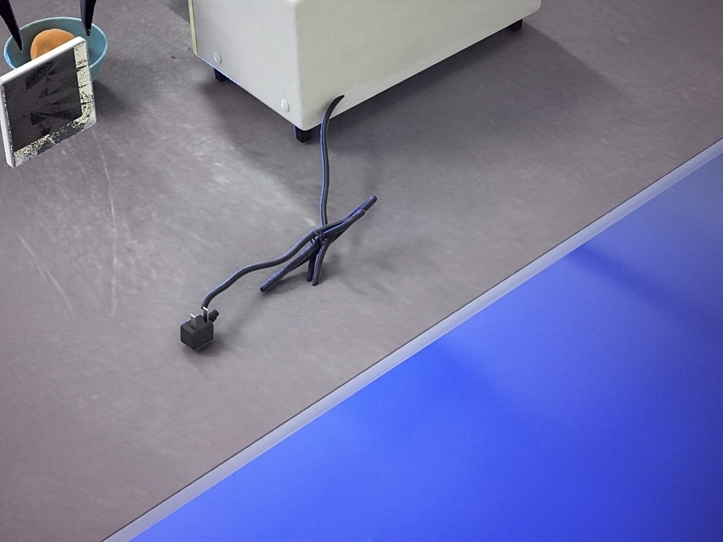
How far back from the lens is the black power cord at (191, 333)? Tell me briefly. Maybe 247 centimeters.
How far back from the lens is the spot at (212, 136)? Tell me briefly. I'd say 275 centimeters.
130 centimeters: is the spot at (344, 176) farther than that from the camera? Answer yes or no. yes
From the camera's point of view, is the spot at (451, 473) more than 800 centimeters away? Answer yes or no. no
